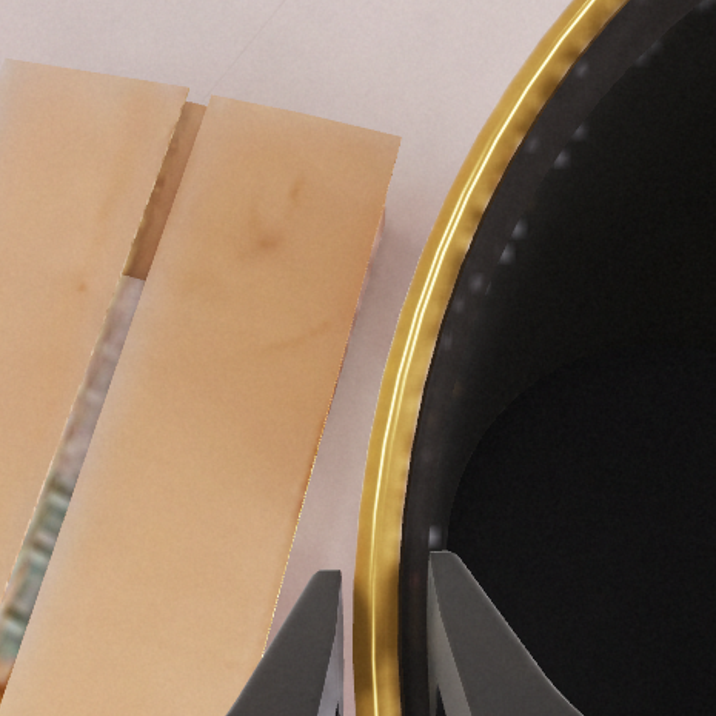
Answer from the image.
Query: Tell me if pixel (50, 510) is beyond 170 centimetres from the camera.
Result: no
Query: What's the depth of pixel (704, 276) in this frame? Answer in a sentence.
Result: Judging by eye, pixel (704, 276) is 29.9 centimetres from the camera.
Query: Which is farther from the spot the photo was taken from, pixel (274, 601) or pixel (635, 605)? Answer in a sentence.
Result: Of pixel (274, 601) and pixel (635, 605), the one with the larger depth is pixel (274, 601).
Query: Is pixel (699, 359) nearer to the camera than pixel (219, 134), or the other way round? Answer in a sentence.
Result: Checking pixel (219, 134) against pixel (699, 359), the one with less depth is pixel (699, 359).
Query: For this image, determine the depth of pixel (421, 344). Answer in a sentence.
Result: Judging by eye, pixel (421, 344) is 10.4 centimetres from the camera.
Query: Find the real distance, not the image one, between pixel (274, 601) and pixel (219, 134). Answer in a sentence.
Result: Going straight from pixel (274, 601) to pixel (219, 134) covers 38.0 centimetres.
Query: Tell me the distance between pixel (704, 276) and pixel (421, 344). Answer in a sentence.
Result: The direct distance between pixel (704, 276) and pixel (421, 344) works out to 22.4 centimetres.
